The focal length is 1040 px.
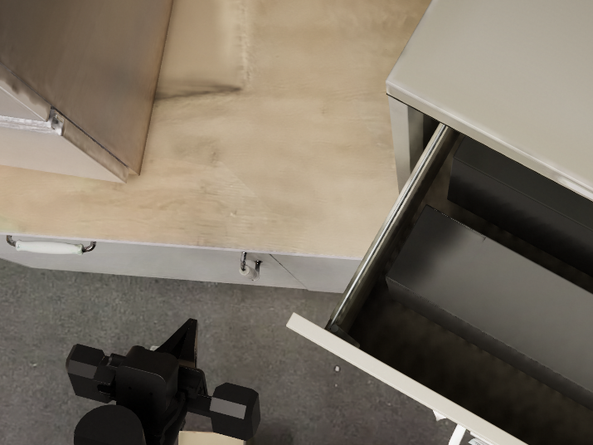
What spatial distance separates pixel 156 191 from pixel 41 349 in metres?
1.02

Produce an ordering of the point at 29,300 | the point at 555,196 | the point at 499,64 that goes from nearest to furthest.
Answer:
1. the point at 499,64
2. the point at 555,196
3. the point at 29,300

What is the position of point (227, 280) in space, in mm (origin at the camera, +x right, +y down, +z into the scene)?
(-140, 117, 2120)

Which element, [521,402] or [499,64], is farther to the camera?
[521,402]

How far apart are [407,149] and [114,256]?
1.17 metres

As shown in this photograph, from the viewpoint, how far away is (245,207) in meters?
1.41

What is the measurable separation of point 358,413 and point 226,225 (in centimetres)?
93.3

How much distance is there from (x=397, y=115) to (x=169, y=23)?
2.770 ft

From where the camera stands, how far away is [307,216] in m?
1.40

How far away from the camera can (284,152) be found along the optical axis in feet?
4.66

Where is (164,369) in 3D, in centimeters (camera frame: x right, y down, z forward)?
(-11.6, 13.0, 91.8)

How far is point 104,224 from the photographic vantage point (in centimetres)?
143.2

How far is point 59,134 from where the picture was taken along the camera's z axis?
113.3cm

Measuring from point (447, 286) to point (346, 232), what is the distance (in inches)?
25.41

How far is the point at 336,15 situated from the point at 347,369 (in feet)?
3.28

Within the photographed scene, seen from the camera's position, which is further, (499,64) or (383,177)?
(383,177)

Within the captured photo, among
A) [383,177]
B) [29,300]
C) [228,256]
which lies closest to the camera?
[383,177]

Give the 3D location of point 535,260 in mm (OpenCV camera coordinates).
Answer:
(209, 33, 912)

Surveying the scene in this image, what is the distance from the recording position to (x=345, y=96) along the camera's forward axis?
55.96 inches

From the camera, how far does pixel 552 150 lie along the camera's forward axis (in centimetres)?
60.5

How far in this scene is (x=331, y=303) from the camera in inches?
89.21

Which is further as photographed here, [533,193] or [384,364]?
[533,193]

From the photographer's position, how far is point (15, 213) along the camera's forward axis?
1.45m
